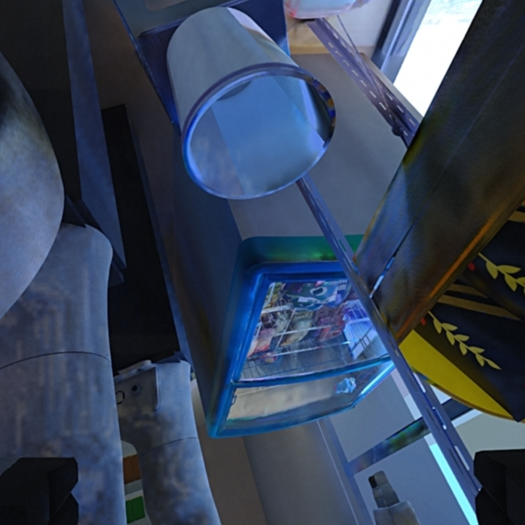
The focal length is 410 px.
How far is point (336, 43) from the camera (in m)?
1.166
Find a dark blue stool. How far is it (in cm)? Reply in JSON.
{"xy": [140, 25], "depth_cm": 68.8}
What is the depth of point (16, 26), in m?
0.645
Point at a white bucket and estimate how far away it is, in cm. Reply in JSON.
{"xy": [236, 92], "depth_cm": 81.3}
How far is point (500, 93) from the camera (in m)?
0.340
